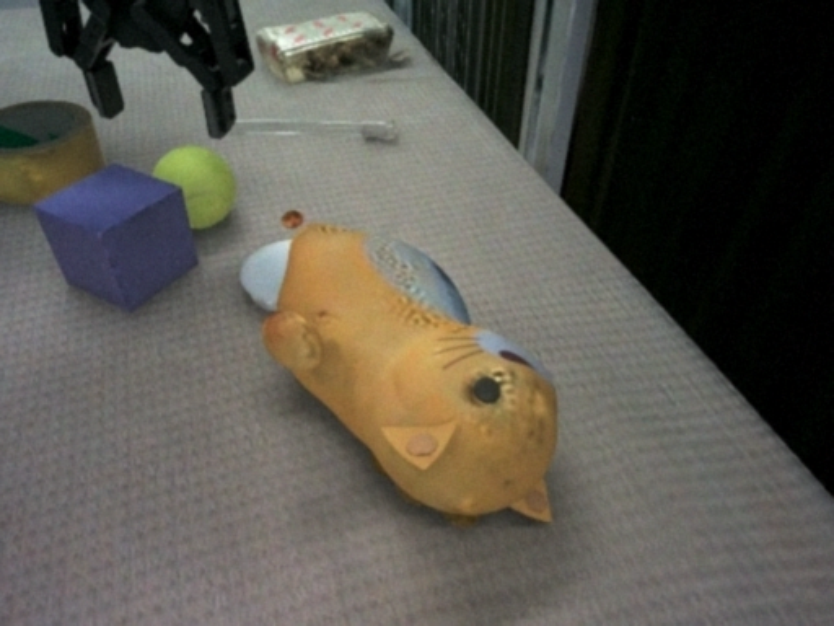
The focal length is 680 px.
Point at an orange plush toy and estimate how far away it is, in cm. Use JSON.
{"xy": [425, 379], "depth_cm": 33.2}
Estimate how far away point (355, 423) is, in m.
0.371
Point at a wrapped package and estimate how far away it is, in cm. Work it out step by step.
Pixel: (368, 39)
Opposite edges: (262, 59), (394, 35)
Size in pixels = sqrt((394 - 262)**2 + (59 - 35)**2) = 134 px
Actual size ~ 15.7 cm
Depth = focal length * actual size / size in pixels = 680 * 15.7 / 134 = 79.7 cm
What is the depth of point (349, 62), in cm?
80.0
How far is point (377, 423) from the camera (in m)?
0.345
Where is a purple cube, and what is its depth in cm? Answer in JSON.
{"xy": [100, 222], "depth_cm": 45.3}
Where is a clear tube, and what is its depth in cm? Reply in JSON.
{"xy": [266, 129], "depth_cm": 68.2}
